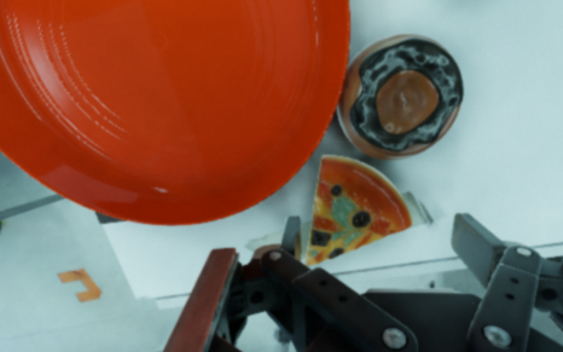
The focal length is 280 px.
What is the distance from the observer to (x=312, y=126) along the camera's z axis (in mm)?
144

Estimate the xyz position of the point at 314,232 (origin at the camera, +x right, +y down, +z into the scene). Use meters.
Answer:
(0.021, 0.033, 0.159)

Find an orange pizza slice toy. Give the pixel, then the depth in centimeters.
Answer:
(343,226), 15.4 centimeters

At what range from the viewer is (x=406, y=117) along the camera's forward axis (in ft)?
0.42

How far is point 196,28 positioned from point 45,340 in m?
1.80

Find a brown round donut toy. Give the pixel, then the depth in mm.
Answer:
(410, 109), 128 mm

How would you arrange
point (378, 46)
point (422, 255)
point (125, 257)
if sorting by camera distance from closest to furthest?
point (378, 46) → point (422, 255) → point (125, 257)

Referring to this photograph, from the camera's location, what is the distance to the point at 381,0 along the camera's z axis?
134mm

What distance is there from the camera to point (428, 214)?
162 millimetres

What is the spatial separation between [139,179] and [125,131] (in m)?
0.03

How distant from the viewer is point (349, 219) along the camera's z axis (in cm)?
15.2

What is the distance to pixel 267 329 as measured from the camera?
1258 mm

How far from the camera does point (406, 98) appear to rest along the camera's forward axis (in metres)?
0.13

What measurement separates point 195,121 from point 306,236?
92mm

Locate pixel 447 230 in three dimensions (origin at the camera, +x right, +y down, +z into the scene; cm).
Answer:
(10.7, 3.5, 16.4)

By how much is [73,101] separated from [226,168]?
0.276 ft

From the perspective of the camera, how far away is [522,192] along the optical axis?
15.0 cm

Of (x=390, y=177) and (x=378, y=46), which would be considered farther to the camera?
(x=390, y=177)

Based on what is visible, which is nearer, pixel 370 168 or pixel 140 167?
pixel 370 168
